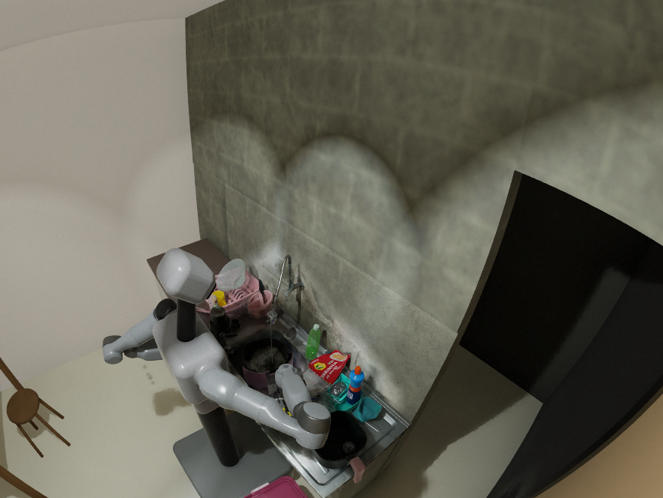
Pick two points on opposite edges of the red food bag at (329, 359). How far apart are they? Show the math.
True size ≈ 16.2 cm
Edge pixels: (319, 376), (336, 349)
Apparent size = √((336 − 319)² + (376 − 349)²) = 32 px
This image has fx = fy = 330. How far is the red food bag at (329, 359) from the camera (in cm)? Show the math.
Depth = focal length × true size / apparent size = 330 × 16.2 / 32 = 167.1 cm
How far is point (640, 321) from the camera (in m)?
0.93
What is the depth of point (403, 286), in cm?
118.3
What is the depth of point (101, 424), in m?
2.00
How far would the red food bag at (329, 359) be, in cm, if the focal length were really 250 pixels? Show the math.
Depth = focal length × true size / apparent size = 250 × 16.2 / 32 = 126.6 cm
